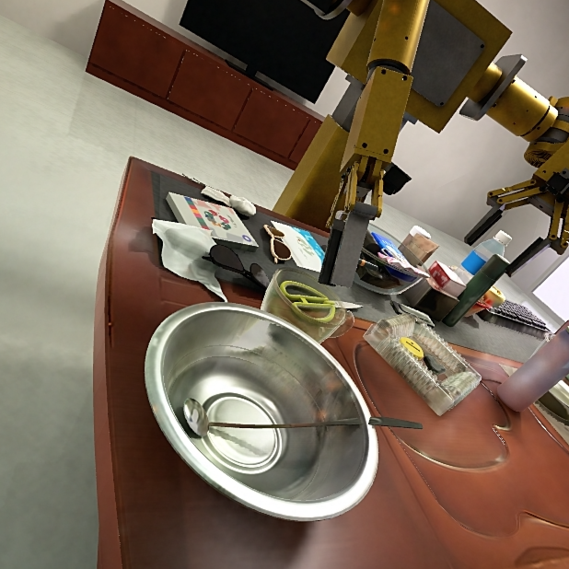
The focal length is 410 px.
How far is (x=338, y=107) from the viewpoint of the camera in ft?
3.581

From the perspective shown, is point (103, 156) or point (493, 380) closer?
point (493, 380)

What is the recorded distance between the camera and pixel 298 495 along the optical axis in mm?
353

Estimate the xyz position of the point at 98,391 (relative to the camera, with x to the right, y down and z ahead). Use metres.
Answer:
(-0.174, 0.101, 0.389)

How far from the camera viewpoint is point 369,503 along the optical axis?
0.416m

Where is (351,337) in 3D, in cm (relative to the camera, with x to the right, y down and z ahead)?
(10.7, 8.5, 66.7)

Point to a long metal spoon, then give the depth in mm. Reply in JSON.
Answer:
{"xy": [200, 420], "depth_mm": 373}

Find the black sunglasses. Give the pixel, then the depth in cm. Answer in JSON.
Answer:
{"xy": [216, 253], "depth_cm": 57.6}

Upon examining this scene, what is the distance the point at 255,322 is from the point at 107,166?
1780mm

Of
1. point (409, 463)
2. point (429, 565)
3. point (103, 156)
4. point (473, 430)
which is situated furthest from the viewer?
point (103, 156)

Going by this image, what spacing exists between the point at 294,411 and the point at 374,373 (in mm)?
217

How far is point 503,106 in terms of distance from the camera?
1.027 metres

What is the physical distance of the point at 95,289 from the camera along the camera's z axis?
125.5 centimetres

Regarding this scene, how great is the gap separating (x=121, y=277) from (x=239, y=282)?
18.2 cm

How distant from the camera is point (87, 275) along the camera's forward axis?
4.218 ft

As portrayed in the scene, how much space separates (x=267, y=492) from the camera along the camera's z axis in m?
0.355

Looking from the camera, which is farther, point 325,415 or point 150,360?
point 325,415

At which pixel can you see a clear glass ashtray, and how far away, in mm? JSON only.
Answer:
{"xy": [389, 330], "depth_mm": 688}

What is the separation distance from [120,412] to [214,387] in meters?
0.100

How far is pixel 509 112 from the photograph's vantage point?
1.033 metres

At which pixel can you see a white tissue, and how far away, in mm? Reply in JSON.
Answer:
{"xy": [190, 243], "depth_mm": 582}
